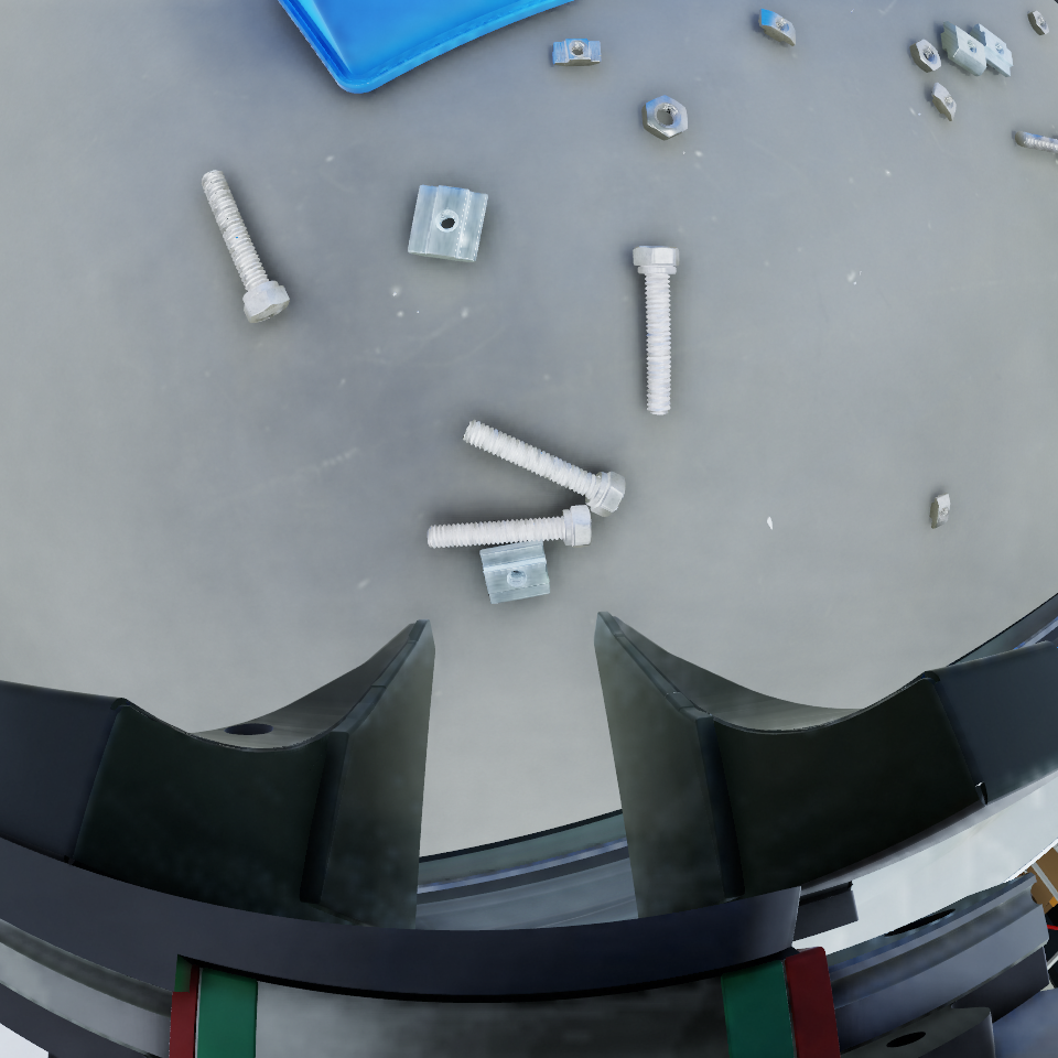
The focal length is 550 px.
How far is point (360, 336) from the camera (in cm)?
14.8
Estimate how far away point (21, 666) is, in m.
0.18
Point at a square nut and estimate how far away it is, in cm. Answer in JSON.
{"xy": [431, 218], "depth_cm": 13.0}
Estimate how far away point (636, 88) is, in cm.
12.3
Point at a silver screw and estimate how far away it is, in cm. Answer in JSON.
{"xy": [579, 517], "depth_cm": 16.3}
